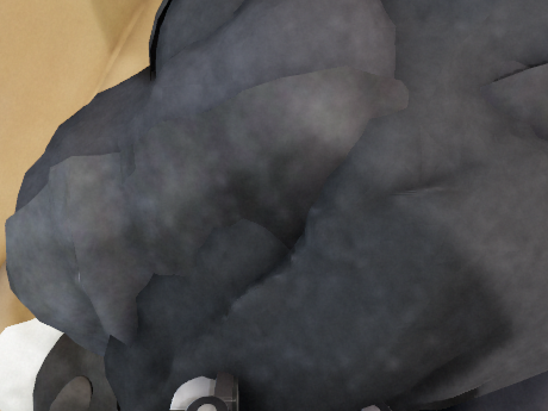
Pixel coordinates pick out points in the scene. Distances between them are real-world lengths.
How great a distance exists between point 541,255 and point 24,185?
0.622ft

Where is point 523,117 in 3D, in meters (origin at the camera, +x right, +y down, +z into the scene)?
(0.061, -0.022, 0.101)

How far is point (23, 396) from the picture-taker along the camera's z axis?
322 millimetres

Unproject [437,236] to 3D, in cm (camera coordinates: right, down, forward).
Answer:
(3.5, 0.7, 8.8)

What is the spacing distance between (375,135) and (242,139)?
3.3 centimetres

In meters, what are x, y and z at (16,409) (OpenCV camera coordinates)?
(-0.206, 0.163, 0.325)

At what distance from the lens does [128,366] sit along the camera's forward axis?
0.16 m

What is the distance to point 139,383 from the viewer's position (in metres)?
0.16

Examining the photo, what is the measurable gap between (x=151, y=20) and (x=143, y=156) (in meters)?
0.39

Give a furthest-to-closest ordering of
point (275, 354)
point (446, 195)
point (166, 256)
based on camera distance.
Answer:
point (166, 256)
point (275, 354)
point (446, 195)

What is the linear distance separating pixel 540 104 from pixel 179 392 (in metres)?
0.12

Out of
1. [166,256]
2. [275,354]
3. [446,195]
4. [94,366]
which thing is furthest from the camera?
[94,366]

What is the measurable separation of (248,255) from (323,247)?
0.094 ft

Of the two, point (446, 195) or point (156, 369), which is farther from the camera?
point (156, 369)

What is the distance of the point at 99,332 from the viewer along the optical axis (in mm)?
182

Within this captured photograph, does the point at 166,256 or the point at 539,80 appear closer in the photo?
the point at 539,80

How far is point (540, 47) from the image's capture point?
0.319 feet

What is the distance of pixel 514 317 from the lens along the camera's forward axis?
9.8 centimetres

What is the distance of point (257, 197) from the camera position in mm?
110

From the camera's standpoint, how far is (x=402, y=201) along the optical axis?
0.09 metres

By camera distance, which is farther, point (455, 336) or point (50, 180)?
point (50, 180)

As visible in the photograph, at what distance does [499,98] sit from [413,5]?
3.1 centimetres

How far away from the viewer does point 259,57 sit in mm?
98
